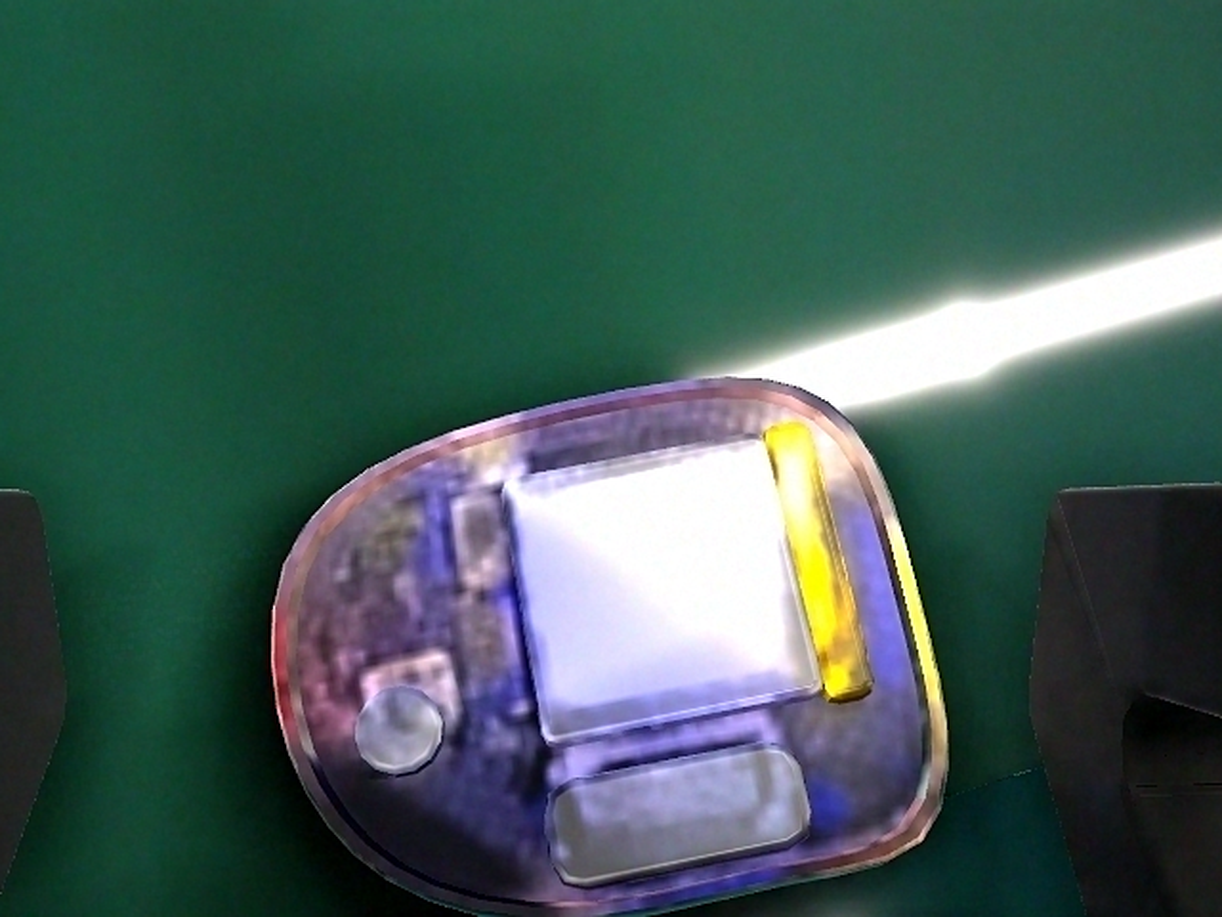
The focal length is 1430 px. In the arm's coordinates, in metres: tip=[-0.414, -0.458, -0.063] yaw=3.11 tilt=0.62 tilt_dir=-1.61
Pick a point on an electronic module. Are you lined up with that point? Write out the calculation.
Electronic module: at (592, 577)
Where the gripper would land if lowered vertically: (552, 626)
Error right in the image: about 0.003 m
Error up in the image: about 0.003 m
Image right, in the arm's axes = (cos(yaw), sin(yaw)) = (cos(3.11), sin(3.11)) = (-1.000, 0.032)
Image up, in the arm's axes = (-sin(yaw), cos(yaw)) = (-0.032, -1.000)
Move = error right * image right + error up * image up = 0.003 * (-1.000, 0.032) + 0.003 * (-0.032, -1.000) = (-0.003, -0.003) m
New position = tip + move = (-0.414, -0.458) + (-0.003, -0.003) = (-0.417, -0.461) m
Distance to move = sqrt((-0.003)^2 + (-0.003)^2) = 0.004 m
Lined up (within 0.02 m)? 0.004 < 0.02, so yes
